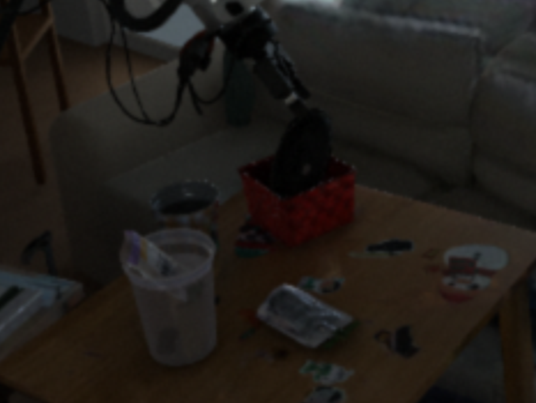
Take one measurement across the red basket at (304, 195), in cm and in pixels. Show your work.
Real size ≈ 16.7 cm
Edge pixels: (248, 210), (354, 182)
Size in the image = √((354 − 248)² + (210 − 182)²) = 110 px
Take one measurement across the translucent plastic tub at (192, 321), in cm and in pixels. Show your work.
Real size ≈ 16.8 cm
Edge pixels: (169, 230), (169, 365)
Size in the image = 365 − 230 = 135 px
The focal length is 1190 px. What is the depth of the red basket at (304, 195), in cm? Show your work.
Depth = focal length × real size / size in the image = 1190 × 16.7 / 110 = 180.7 cm
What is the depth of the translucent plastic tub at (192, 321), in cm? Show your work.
Depth = focal length × real size / size in the image = 1190 × 16.8 / 135 = 148.1 cm
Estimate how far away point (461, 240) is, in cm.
171.5
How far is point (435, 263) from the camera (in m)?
1.665
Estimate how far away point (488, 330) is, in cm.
234.5
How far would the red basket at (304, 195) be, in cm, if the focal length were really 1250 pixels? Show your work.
Depth = focal length × real size / size in the image = 1250 × 16.7 / 110 = 189.8 cm
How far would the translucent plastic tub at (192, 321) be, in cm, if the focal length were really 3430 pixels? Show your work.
Depth = focal length × real size / size in the image = 3430 × 16.8 / 135 = 426.8 cm
